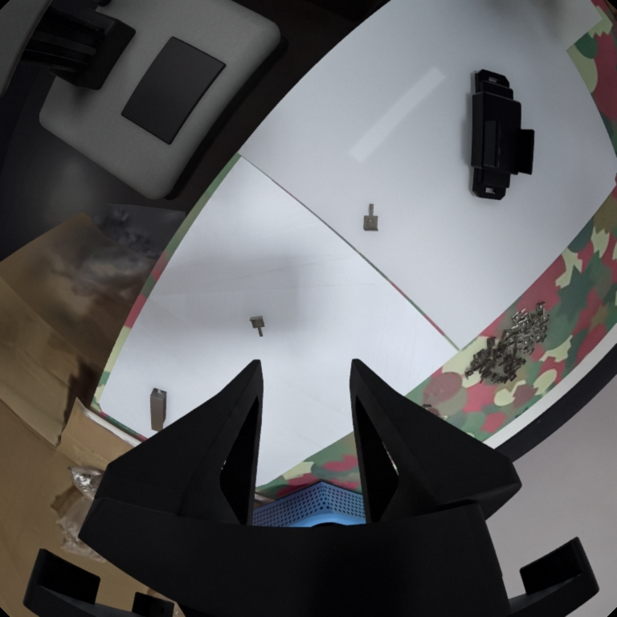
Of the spot at (149, 194) and the metal bar at (157, 394), which is a longer way from the camera?
a) the metal bar at (157, 394)
b) the spot at (149, 194)

b

Along the viewing direction, how far away is the spot at (50, 413)?
a) 62 cm
b) 32 cm

b

In terms of depth, which comes first from the camera: the spot at (428, 56) or the spot at (236, 312)?
a) the spot at (428, 56)
b) the spot at (236, 312)

a

Which one's nearer, the spot at (166, 401) or the spot at (410, 198)?
a) the spot at (410, 198)
b) the spot at (166, 401)

a

The spot at (489, 107) — depth?
a) 11 cm
b) 5 cm

a

